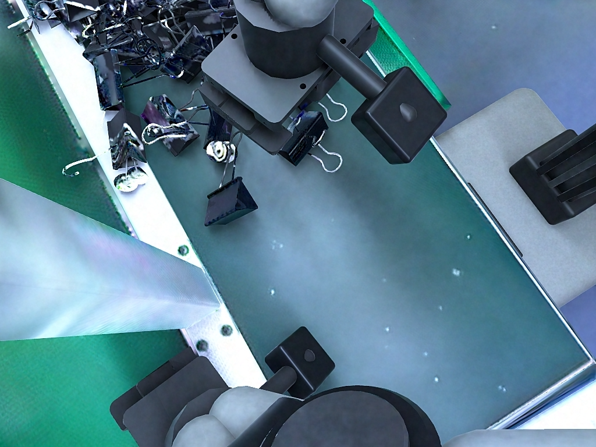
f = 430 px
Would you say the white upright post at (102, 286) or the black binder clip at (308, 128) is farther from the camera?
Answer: the black binder clip
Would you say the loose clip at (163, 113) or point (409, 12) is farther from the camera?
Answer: point (409, 12)
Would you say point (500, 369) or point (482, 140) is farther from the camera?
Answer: point (482, 140)
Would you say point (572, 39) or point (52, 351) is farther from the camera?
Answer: point (572, 39)
